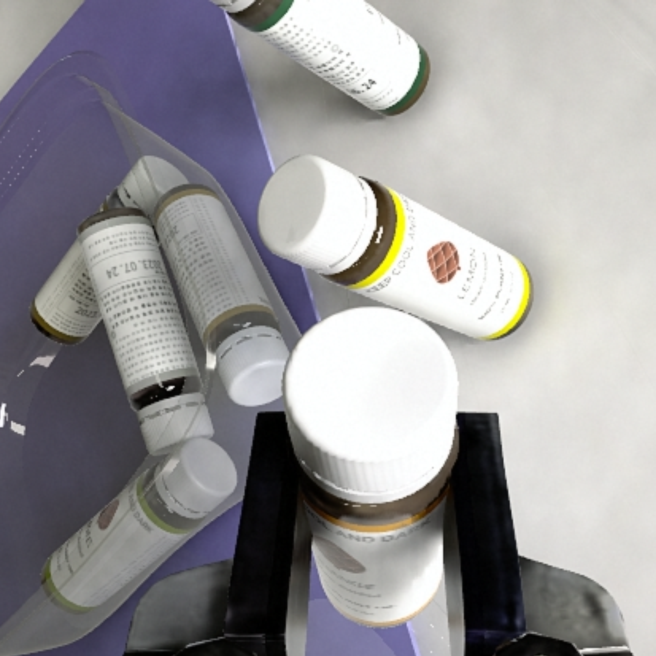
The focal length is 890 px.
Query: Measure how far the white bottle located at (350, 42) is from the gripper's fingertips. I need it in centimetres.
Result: Approx. 14.7 centimetres
